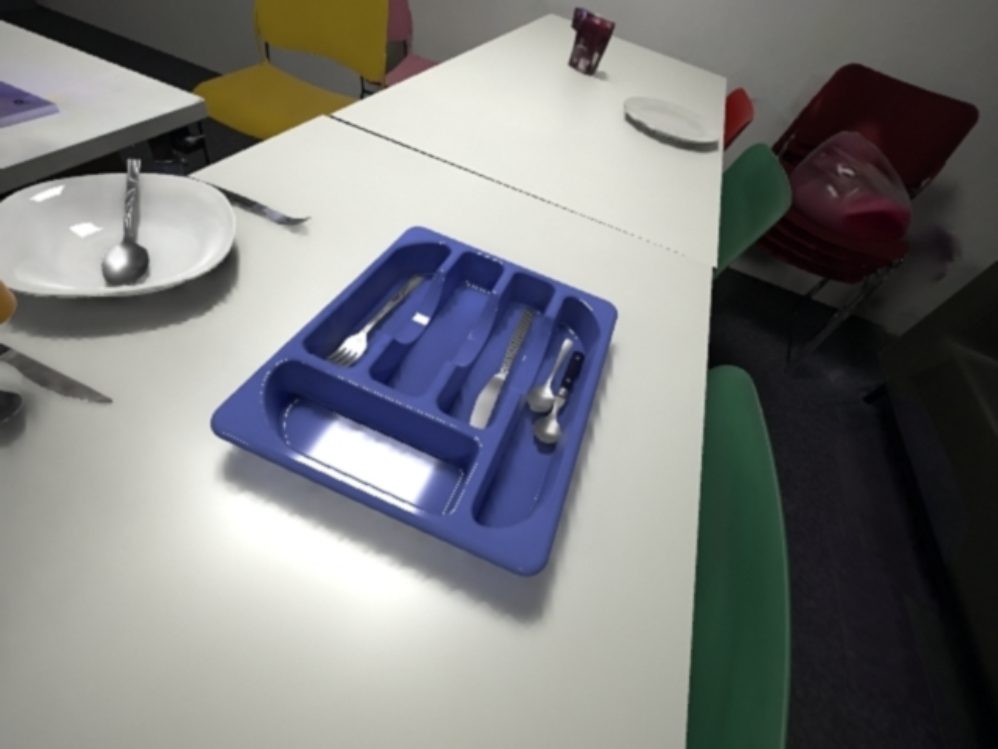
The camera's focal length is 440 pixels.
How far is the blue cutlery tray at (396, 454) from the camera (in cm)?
41.2
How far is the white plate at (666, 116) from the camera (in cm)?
110.9
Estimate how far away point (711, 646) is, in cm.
38.6
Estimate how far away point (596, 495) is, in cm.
41.1
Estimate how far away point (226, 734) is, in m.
0.259
